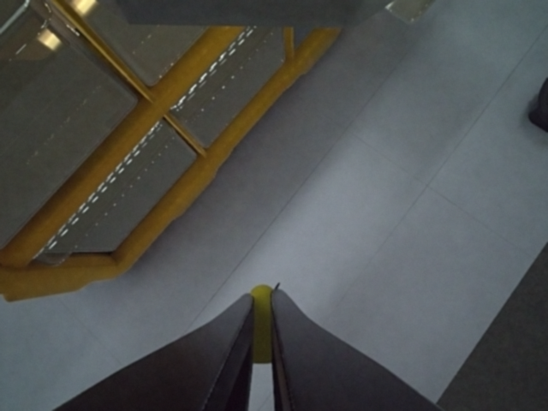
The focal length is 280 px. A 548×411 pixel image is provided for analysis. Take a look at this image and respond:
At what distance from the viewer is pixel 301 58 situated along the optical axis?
0.864ft

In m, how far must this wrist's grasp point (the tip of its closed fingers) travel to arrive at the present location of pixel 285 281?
0.156

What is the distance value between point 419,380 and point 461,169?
0.187 meters

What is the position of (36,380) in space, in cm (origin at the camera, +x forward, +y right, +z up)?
(25.9, -21.9, -16.1)

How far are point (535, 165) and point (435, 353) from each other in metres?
0.188

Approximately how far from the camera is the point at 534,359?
30.46 inches

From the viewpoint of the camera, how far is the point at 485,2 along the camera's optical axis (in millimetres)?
283

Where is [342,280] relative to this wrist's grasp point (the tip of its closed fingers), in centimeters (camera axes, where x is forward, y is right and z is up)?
(14.8, 6.4, -3.0)

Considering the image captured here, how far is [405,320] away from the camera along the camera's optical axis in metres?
0.240

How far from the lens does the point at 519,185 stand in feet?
0.822

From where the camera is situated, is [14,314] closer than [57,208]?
No

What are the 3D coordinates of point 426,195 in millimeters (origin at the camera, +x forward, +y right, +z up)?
(256, 139, 9)

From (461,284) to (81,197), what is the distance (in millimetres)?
292

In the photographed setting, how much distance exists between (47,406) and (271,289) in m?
0.297

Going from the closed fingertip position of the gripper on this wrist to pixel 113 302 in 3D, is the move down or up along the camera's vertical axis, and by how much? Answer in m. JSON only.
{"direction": "down", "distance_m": 0.055}

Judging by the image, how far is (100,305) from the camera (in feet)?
0.871

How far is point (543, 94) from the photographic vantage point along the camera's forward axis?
23.0 centimetres

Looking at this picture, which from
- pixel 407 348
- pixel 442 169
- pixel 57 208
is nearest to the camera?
pixel 57 208

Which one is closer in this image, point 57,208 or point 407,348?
point 57,208

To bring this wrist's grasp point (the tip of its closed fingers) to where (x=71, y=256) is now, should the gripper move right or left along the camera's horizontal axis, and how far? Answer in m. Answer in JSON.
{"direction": "left", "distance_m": 0.144}

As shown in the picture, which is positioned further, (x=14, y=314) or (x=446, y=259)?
(x=14, y=314)

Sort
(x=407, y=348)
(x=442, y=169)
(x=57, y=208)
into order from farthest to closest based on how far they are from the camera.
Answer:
(x=442, y=169), (x=407, y=348), (x=57, y=208)

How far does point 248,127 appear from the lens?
26.3 centimetres

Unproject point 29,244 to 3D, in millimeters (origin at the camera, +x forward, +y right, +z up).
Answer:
(155, -135, -22)

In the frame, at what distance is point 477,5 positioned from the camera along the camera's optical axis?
0.283 meters

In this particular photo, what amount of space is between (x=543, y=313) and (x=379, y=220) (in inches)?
35.36

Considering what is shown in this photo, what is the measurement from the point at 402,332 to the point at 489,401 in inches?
32.66
